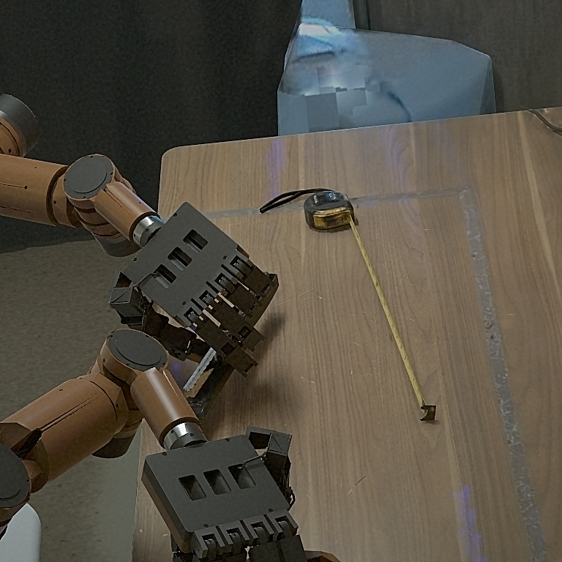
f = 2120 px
how far away is the tape measure seen at (326, 203) from the camera in this shot
Measure in m. Just the number.

3.1

how far away is pixel (541, 188) from the camera in this shot
Measure in m. Just the number.

3.1

how far away is pixel (117, 486) from the camera in this shot
Measure in m. Just the number.

4.1

how far away is pixel (114, 381) from the camera in this shot
Measure in m. Just the number.

2.4

how far away is pixel (409, 366) from the camera in this shot
Measure in m. Just the number.

2.8

how far away is pixel (481, 521) from the camera in this shot
Measure in m. Just the number.

2.5

